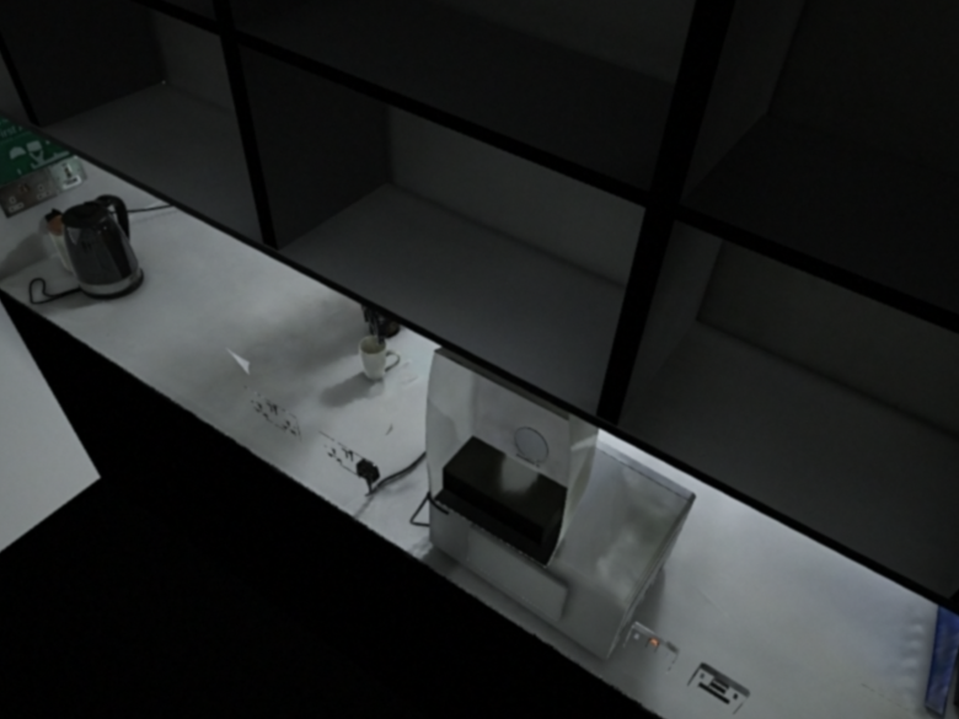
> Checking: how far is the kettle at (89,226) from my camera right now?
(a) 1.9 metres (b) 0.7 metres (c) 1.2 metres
a
